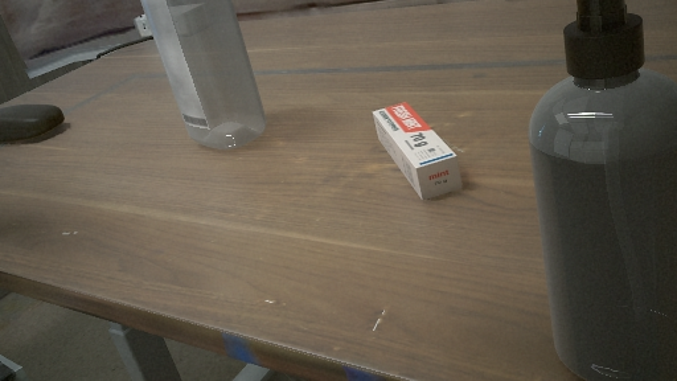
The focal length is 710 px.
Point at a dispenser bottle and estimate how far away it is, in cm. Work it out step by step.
Location: (221, 90)
Opposite edges: (169, 80), (248, 54)
Size in pixels = √((248 - 169)² + (80 - 54)²) = 83 px
Physical size ≈ 8.9 cm
Depth = focal length × physical size / size in pixels = 710 × 8.9 / 83 = 76.1 cm
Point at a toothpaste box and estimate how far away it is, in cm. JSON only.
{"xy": [435, 156], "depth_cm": 55.2}
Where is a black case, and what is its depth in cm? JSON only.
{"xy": [36, 125], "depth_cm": 93.6}
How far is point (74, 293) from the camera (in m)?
0.565
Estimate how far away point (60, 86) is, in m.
1.207
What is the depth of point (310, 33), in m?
1.121
